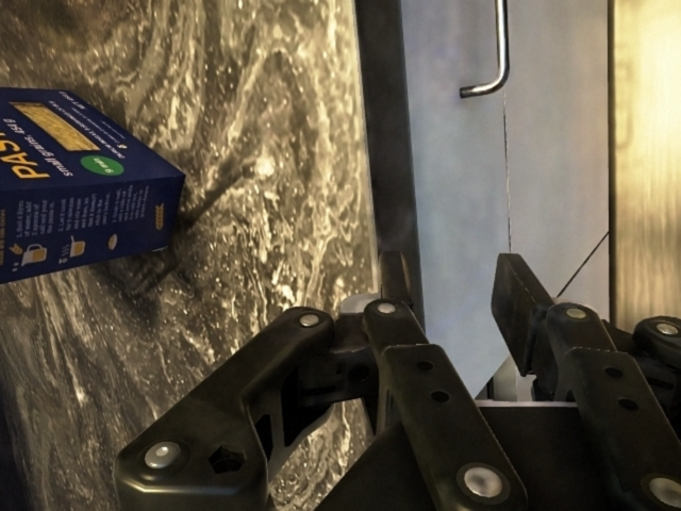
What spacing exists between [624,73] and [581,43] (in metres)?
0.338

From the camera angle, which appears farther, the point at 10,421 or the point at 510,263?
the point at 10,421

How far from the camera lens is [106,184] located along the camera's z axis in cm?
22.3

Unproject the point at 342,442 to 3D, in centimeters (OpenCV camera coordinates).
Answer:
(0.1, 8.7, 23.6)

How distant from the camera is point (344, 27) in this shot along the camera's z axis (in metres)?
0.191

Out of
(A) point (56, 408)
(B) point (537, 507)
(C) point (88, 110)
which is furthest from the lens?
(A) point (56, 408)

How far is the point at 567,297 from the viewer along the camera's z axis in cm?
57.1

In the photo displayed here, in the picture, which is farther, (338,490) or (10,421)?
(10,421)

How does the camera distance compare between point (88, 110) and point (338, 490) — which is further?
point (88, 110)

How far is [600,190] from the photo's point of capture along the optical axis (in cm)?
76.3

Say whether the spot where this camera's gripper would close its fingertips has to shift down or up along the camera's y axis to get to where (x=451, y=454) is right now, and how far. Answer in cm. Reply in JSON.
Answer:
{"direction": "down", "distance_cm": 2.2}

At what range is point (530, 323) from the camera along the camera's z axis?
0.132m

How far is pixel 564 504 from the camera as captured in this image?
75 mm

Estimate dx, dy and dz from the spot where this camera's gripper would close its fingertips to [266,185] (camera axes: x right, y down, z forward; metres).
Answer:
(-0.069, -0.039, 0.060)

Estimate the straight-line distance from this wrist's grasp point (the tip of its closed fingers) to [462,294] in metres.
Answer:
0.144

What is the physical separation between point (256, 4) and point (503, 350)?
0.289 meters

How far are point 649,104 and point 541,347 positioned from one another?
92.0cm

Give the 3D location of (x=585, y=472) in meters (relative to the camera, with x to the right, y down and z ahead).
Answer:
(0.039, 0.035, 0.081)

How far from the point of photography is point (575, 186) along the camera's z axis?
595 mm

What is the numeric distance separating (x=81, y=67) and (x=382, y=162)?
0.197 m

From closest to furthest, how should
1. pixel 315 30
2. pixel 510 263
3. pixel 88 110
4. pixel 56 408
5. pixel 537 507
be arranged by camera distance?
pixel 537 507 → pixel 510 263 → pixel 315 30 → pixel 88 110 → pixel 56 408

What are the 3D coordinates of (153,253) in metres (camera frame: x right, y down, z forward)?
(-0.106, -0.001, 0.287)

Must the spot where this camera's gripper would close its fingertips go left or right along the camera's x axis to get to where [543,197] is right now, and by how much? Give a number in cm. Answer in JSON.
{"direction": "right", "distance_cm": 15.1}

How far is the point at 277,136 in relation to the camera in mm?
220

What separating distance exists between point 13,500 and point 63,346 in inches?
9.70

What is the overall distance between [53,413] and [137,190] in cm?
26.5

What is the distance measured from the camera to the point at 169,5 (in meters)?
0.240
